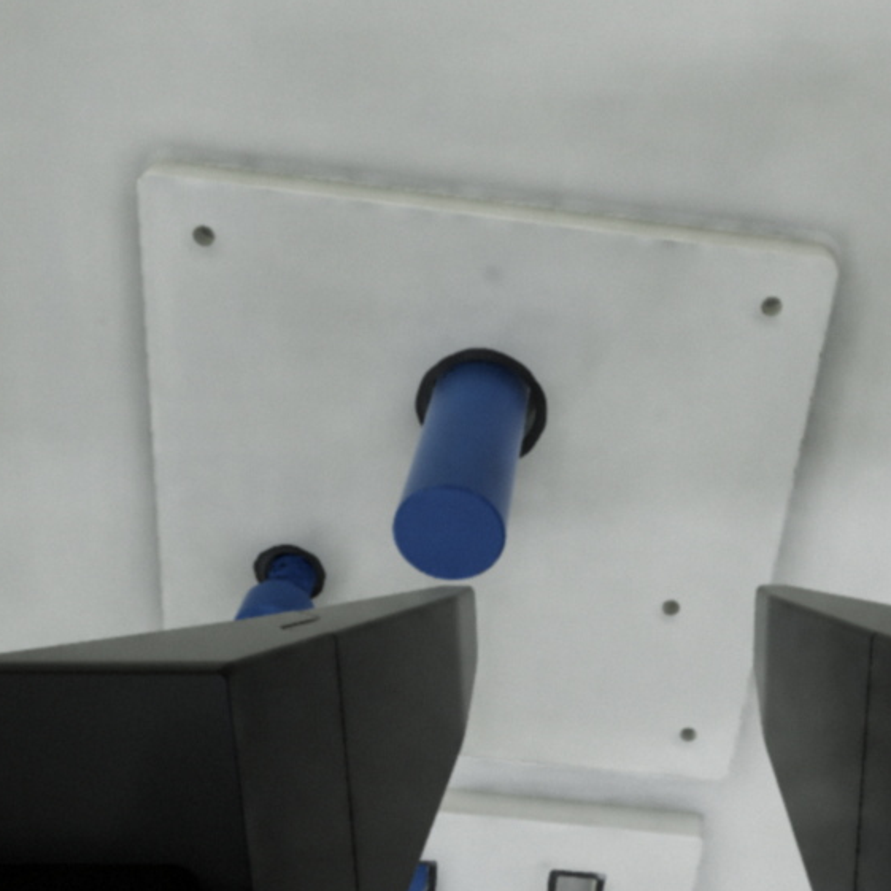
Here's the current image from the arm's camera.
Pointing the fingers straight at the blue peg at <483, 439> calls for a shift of 2.0 centimeters left and 1.0 centimeters up.
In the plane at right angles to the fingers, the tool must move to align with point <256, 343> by 6.0 centimeters left and 1.9 centimeters up.
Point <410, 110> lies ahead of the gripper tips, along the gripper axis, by 6.5 centimeters.
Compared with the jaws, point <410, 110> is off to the left.
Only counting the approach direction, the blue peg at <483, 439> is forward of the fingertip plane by 3.9 centimeters.
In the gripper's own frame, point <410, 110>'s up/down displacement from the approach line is 5.6 centimeters up.
